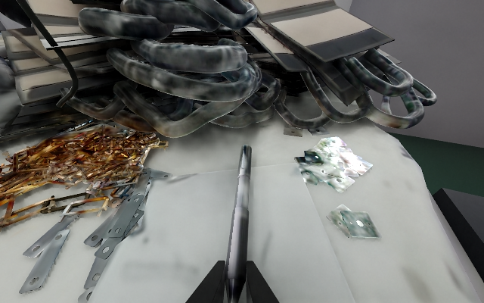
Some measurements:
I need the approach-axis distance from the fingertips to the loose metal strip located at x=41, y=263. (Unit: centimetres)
around 1.2 cm

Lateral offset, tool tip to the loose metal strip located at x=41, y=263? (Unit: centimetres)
left by 12.6 cm

